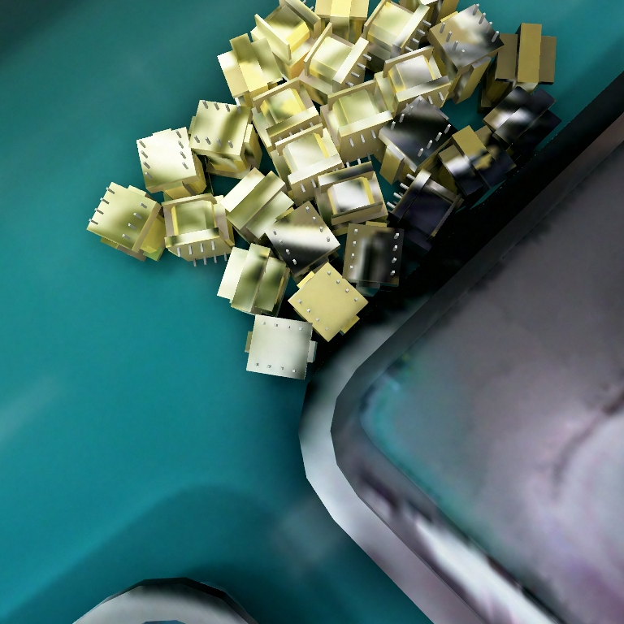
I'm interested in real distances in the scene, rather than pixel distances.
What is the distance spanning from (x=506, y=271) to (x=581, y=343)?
28mm

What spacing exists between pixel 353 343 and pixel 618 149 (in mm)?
101

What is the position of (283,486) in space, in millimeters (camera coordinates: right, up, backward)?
(-8, -49, -91)

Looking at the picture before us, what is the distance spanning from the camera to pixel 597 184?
0.312 feet

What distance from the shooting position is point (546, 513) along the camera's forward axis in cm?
8.6

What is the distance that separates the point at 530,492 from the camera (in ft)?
0.284

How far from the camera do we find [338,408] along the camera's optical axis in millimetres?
79

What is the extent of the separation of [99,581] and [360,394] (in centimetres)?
9.0

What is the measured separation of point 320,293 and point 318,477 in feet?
0.139

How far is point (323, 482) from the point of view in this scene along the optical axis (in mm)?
70

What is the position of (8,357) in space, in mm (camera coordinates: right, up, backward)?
(-94, -14, -100)

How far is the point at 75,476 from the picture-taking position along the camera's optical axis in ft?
0.310

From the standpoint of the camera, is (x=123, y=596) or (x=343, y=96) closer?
(x=123, y=596)

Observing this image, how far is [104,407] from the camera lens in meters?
0.096

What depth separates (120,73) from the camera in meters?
0.109
